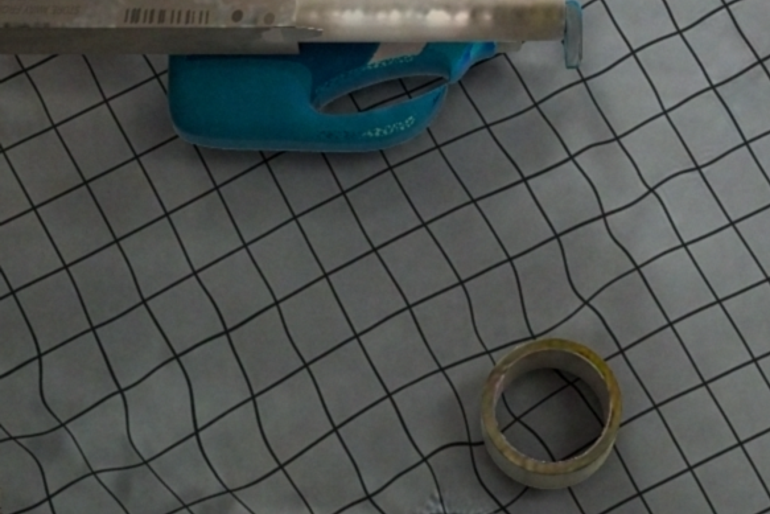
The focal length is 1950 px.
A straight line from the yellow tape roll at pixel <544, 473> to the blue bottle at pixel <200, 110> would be 0.33 meters long.
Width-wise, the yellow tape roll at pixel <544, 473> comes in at 0.09 meters.
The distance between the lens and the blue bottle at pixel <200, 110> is 1.29 meters.
